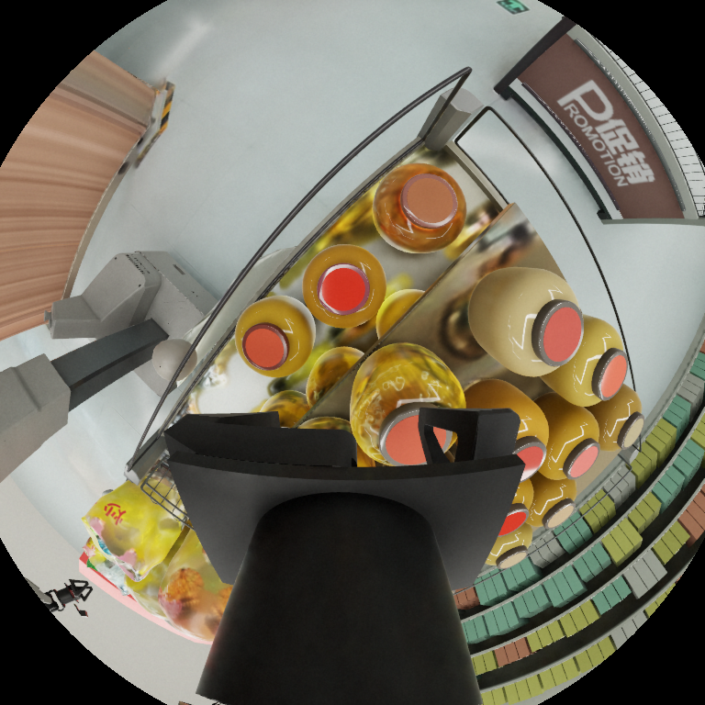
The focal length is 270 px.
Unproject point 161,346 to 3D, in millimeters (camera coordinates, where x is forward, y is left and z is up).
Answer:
(305, 255, 8)

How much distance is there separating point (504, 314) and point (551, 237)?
1.303 m

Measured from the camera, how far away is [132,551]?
1.234 ft

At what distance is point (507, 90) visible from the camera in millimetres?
747

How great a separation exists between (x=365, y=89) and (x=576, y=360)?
4.471 feet

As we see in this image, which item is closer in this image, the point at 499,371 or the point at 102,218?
the point at 499,371

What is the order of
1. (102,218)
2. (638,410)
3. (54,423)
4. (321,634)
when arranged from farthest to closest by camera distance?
(102,218) > (54,423) > (638,410) > (321,634)

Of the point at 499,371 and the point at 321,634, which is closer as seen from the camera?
the point at 321,634

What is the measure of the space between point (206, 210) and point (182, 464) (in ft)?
4.371

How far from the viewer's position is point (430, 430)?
15.3cm

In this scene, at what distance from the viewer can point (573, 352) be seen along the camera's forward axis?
0.221 metres

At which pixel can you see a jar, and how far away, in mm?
[545,331], 213 mm

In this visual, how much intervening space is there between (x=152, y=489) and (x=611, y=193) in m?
2.179

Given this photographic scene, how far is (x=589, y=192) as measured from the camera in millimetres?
948

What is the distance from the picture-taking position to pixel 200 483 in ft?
0.208

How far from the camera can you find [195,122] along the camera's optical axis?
0.857m

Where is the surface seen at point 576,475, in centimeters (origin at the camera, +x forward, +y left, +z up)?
(28.1, -33.0, -18.3)

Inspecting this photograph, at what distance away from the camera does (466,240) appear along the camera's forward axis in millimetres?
449
